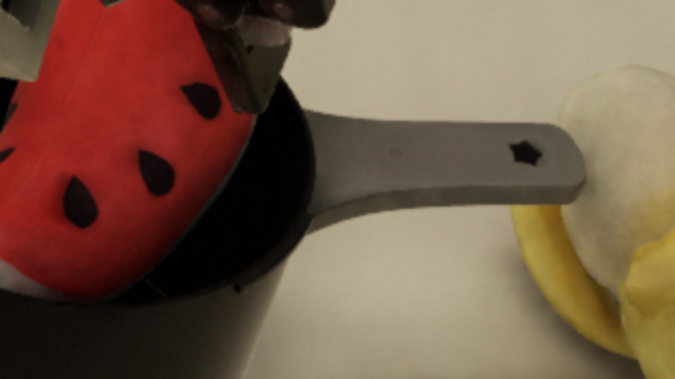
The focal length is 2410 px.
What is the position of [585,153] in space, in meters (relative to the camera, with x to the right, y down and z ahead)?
(0.062, -0.009, 0.602)

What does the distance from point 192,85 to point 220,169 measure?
21mm

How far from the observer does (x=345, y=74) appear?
698mm

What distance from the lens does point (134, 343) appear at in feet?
1.687

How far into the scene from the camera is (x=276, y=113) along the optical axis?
57.2 cm

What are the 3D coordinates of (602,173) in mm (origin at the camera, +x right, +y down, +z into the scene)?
(66, -4, 596)

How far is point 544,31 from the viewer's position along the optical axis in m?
0.719

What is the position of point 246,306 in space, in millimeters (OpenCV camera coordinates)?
(-20, 26, 532)

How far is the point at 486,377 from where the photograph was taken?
61.6 centimetres

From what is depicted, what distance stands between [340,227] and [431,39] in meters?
0.086

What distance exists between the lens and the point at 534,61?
0.709 m

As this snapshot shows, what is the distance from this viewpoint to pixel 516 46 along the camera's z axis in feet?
2.340

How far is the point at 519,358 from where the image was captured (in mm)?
622

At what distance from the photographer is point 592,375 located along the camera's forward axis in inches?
24.39

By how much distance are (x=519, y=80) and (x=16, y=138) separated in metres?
0.215
